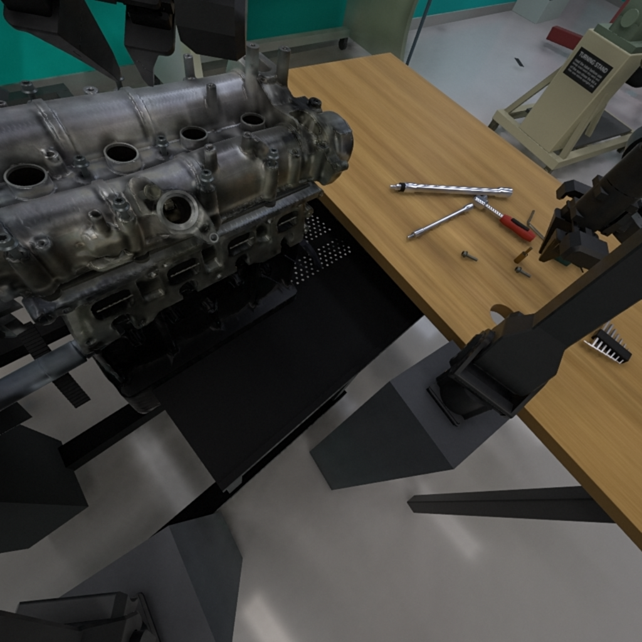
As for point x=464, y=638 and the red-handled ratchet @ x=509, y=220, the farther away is point x=464, y=638.
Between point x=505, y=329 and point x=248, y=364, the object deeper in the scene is point x=248, y=364.
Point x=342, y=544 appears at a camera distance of 1014mm.
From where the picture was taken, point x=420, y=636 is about 943mm away.
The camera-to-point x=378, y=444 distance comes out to 605mm.
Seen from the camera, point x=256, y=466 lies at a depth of 955mm.
